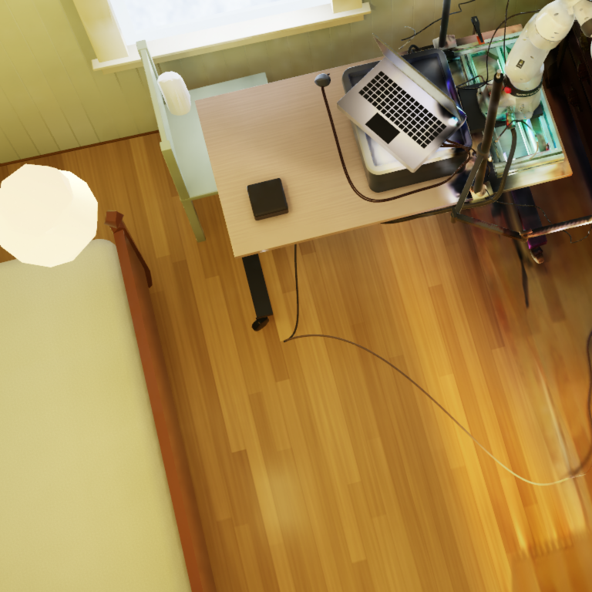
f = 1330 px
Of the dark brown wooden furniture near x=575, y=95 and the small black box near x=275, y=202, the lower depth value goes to the small black box.
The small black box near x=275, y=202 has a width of 0.12m.
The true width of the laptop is 0.36m.
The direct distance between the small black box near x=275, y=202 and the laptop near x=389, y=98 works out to 0.52m.
